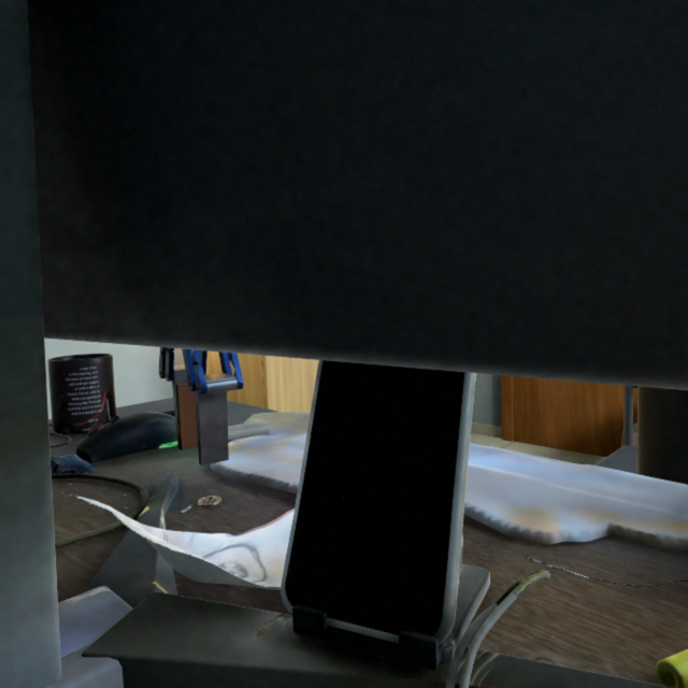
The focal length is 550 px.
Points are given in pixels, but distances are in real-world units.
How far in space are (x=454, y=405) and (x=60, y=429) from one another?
612 mm

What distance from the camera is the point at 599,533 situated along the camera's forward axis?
1.166 ft

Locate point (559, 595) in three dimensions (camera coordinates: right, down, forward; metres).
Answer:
(0.115, 0.133, 0.294)

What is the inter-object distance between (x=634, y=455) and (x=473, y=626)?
1.407 m

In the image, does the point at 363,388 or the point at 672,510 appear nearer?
the point at 363,388

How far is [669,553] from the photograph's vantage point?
333mm

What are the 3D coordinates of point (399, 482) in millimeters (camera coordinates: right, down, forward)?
(24, 59, 235)

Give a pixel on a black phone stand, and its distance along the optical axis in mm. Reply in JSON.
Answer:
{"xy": [425, 655], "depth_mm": 208}

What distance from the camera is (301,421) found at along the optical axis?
2.224 feet

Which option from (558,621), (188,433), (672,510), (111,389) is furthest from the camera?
(111,389)

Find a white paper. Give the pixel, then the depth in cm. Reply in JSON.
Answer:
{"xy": [269, 545], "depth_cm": 30.3}

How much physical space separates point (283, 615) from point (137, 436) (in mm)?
389

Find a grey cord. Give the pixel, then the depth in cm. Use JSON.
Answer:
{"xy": [526, 579], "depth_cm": 23.6}

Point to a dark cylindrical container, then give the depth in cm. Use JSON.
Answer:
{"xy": [92, 383], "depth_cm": 69.8}

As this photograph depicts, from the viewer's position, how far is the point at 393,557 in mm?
226

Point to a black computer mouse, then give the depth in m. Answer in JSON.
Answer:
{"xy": [95, 447], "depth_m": 0.565}

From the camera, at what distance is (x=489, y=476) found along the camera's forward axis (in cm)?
43.9

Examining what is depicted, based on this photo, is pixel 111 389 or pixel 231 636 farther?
pixel 111 389

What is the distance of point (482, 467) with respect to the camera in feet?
1.541

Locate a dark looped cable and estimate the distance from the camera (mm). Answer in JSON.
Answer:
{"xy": [142, 491], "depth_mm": 466}

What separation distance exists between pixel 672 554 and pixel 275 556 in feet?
0.777

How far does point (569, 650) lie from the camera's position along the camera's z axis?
0.817 feet

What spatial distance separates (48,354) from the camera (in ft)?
6.071
